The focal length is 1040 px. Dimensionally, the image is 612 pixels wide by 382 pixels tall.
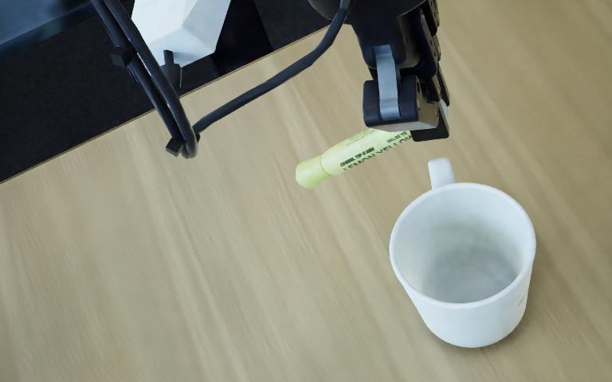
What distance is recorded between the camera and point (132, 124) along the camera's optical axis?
0.923 meters

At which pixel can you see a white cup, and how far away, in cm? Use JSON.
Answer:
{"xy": [484, 229], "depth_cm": 73.9}

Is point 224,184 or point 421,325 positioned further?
point 224,184

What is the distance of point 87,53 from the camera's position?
79.56 inches

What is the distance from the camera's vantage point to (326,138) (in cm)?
86.8

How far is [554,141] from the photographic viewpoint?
0.819m

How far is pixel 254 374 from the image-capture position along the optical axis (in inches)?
30.23

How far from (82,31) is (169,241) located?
130.3 centimetres

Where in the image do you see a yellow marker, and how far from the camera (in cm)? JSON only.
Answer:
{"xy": [371, 138], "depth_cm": 62.8}

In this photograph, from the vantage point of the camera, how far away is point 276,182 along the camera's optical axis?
85.6cm

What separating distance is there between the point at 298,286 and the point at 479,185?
0.567ft

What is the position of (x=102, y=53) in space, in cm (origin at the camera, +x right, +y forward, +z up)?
(-39.4, 201.2, 26.6)

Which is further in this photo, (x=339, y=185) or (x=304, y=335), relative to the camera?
(x=339, y=185)

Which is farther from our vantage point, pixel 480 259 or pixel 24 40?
pixel 24 40

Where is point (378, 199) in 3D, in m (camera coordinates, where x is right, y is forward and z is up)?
(0.057, 0.826, -0.007)

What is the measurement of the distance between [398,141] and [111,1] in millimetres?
304

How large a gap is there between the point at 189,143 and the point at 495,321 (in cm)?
36.5

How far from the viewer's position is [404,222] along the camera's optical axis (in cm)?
70.8

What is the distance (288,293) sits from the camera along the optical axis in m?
0.798
